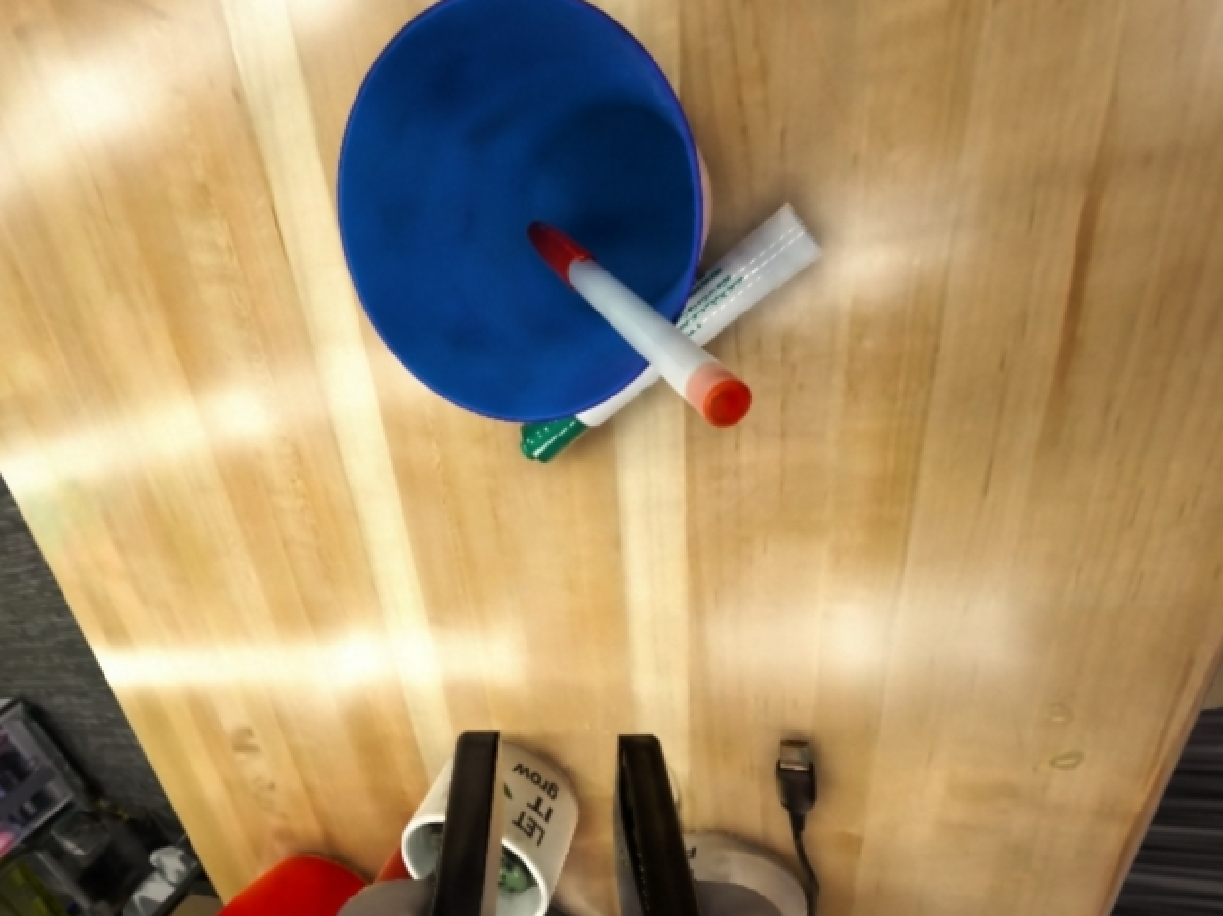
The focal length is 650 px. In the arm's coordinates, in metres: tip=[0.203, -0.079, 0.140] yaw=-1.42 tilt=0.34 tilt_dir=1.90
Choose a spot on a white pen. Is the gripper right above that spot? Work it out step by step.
White pen: at (676, 366)
Where the gripper would land: (686, 458)
Gap right in the picture ≈ 0.010 m
Gap up in the picture ≈ 0.064 m
Picture right, in the arm's axes = (cos(yaw), sin(yaw)) = (cos(-1.42), sin(-1.42)) = (0.150, -0.989)
Picture up, in the arm's axes = (-sin(yaw), cos(yaw)) = (0.989, 0.150)
Move = gap right × picture right + gap up × picture up = 0.010 × (0.150, -0.989) + 0.064 × (0.989, 0.150) = (0.065, 0.000) m
Goal = tip + move = (0.203, -0.079) + (0.065, 0.000) = (0.268, -0.079) m
Distance to move = √(0.065² + 0.000²) = 0.065 m
Lined up (within 0.02 m)? 0.065 ≥ 0.02, so no
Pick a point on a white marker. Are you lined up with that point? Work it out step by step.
White marker: at (784, 249)
Where the gripper would land: (686, 458)
Gap right in the picture ≈ 0.023 m
Gap up in the picture ≈ 0.074 m
Picture right, in the arm's axes = (cos(yaw), sin(yaw)) = (cos(-1.42), sin(-1.42)) = (0.150, -0.989)
Picture up, in the arm's axes = (-sin(yaw), cos(yaw)) = (0.989, 0.150)
Move = gap right × picture right + gap up × picture up = 0.023 × (0.150, -0.989) + 0.074 × (0.989, 0.150) = (0.077, -0.012) m
Goal = tip + move = (0.203, -0.079) + (0.077, -0.012) = (0.280, -0.091) m
Distance to move = √(0.077² + (-0.012)²) = 0.078 m
Lined up (within 0.02 m)? 0.078 ≥ 0.02, so no
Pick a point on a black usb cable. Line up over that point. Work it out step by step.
Black usb cable: at (788, 766)
Where the gripper would land: (686, 458)
Gap right in the picture ≈ 0.059 m
Gap up in the picture ≈ -0.135 m
Picture right, in the arm's axes = (cos(yaw), sin(yaw)) = (cos(-1.42), sin(-1.42)) = (0.150, -0.989)
Picture up, in the arm's axes = (-sin(yaw), cos(yaw)) = (0.989, 0.150)
Move = gap right × picture right + gap up × picture up = 0.059 × (0.150, -0.989) + (-0.135) × (0.989, 0.150) = (-0.125, -0.079) m
Goal = tip + move = (0.203, -0.079) + (-0.125, -0.079) = (0.078, -0.158) m
Distance to move = √((-0.125)² + (-0.079)²) = 0.148 m
Lined up to begin with (within 0.02 m)? 0.148 ≥ 0.02, so no
